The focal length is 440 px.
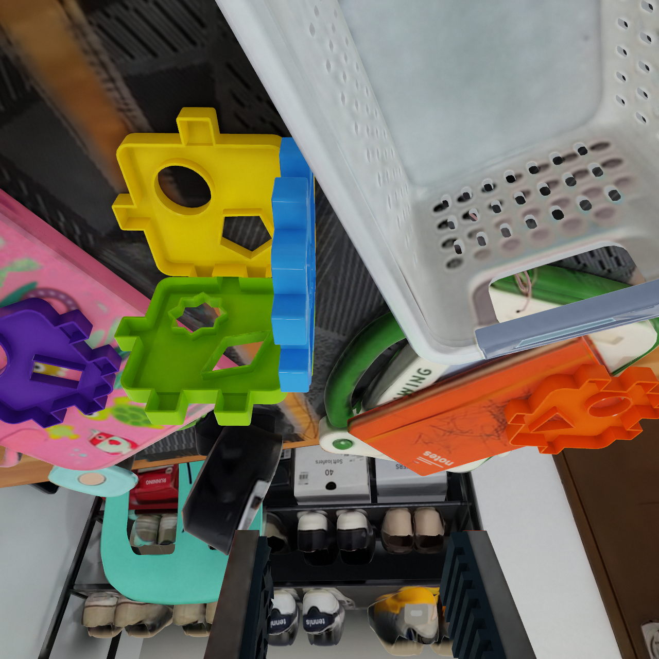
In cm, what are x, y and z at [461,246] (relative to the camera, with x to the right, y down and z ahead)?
(6.9, -4.3, 23.0)

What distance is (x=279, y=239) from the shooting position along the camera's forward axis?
0.595 feet

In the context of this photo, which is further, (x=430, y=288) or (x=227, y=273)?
(x=227, y=273)

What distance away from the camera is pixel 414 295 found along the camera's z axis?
18.4cm

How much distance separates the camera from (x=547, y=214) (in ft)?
0.704

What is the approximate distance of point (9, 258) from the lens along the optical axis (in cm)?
27.8

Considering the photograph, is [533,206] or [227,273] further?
[227,273]

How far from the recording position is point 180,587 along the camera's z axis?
99.0cm

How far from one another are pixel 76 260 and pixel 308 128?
23.8 cm

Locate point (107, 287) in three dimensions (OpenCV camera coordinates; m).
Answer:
(-0.154, -0.030, 0.307)

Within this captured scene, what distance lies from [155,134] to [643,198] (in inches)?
9.65

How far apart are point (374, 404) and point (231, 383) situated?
0.582 feet

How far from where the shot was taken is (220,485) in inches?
15.48

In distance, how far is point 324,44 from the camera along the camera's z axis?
15.1 cm

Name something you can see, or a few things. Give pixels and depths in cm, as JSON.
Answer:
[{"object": "orange plastic toy", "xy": [561, 387], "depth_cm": 33.2}, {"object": "purple plastic toy", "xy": [25, 330], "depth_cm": 31.2}, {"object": "orange notebook", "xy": [443, 412], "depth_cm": 38.5}, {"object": "yellow plastic toy", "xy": [253, 176], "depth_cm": 26.1}]

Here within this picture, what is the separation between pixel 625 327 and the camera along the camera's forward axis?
1.041 ft

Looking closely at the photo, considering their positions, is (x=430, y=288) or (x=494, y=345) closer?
(x=494, y=345)
